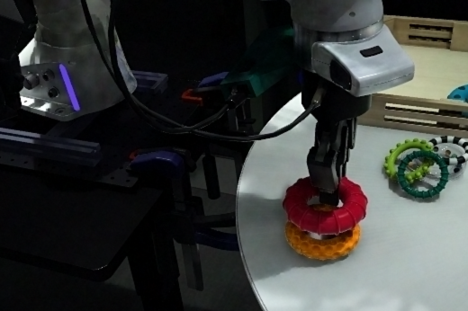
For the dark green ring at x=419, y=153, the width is 0.061 metres.
